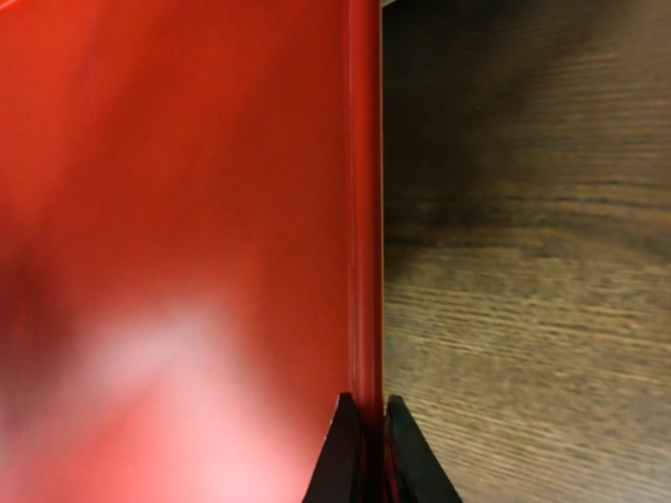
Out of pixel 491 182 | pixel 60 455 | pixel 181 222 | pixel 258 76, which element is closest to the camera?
pixel 258 76

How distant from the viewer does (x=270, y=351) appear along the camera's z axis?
0.13 m

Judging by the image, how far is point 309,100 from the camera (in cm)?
11.7

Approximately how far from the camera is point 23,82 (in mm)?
200

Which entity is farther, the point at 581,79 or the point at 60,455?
the point at 60,455

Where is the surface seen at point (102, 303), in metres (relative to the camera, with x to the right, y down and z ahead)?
(-0.090, 0.020, 0.180)

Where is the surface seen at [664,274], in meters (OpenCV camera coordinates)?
(0.107, 0.008, 0.146)

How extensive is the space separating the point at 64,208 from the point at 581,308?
20.4 cm

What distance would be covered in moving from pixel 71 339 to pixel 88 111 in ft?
0.31

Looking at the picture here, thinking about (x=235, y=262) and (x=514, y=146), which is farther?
(x=514, y=146)

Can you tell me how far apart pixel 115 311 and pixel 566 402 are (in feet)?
0.56

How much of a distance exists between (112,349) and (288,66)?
128 millimetres

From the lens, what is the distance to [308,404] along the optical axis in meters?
0.13

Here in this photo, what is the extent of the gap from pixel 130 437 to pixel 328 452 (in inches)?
4.95

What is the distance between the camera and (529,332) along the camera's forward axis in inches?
6.70

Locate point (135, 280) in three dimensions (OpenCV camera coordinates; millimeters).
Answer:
(-72, 11, 166)

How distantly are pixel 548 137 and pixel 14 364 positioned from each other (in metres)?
0.26

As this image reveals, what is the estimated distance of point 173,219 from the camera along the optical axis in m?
0.15

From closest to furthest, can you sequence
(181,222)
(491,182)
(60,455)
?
(181,222), (491,182), (60,455)

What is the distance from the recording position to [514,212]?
16.9cm

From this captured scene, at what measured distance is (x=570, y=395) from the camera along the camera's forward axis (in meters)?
0.16

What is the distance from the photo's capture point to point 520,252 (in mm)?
169

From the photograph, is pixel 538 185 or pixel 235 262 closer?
pixel 235 262
